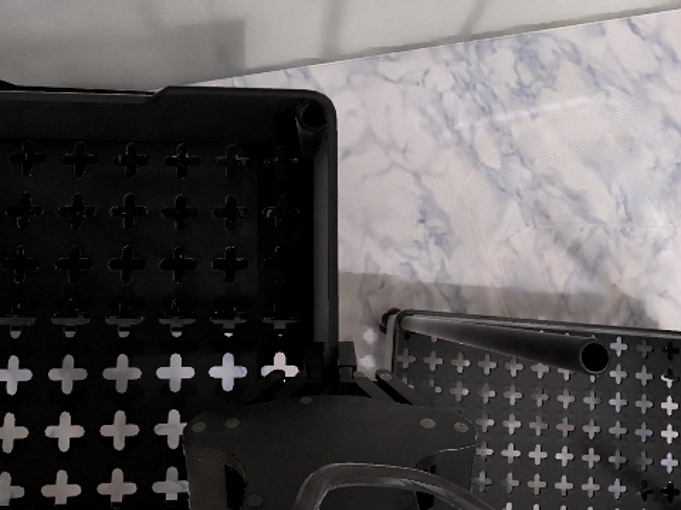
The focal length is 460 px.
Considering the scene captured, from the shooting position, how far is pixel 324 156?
0.683 ft

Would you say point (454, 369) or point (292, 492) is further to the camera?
point (454, 369)

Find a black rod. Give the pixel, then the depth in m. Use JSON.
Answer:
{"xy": [527, 346], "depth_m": 0.179}

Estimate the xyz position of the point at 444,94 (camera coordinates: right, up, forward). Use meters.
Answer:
(0.119, 0.185, 0.531)

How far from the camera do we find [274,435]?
0.135 meters

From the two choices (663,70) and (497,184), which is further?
(663,70)

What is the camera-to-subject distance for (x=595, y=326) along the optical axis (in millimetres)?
414

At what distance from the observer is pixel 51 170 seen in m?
0.236

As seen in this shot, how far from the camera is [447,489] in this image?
0.286 feet

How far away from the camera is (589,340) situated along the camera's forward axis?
149 mm

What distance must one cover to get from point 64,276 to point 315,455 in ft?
0.573

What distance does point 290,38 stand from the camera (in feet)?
1.572

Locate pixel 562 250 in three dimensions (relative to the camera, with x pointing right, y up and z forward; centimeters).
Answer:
(25.1, 0.6, 52.5)

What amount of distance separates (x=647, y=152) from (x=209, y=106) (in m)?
0.545

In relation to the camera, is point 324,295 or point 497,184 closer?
point 324,295

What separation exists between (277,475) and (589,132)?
1.840 ft

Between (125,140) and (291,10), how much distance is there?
0.266m

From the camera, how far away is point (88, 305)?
230 millimetres
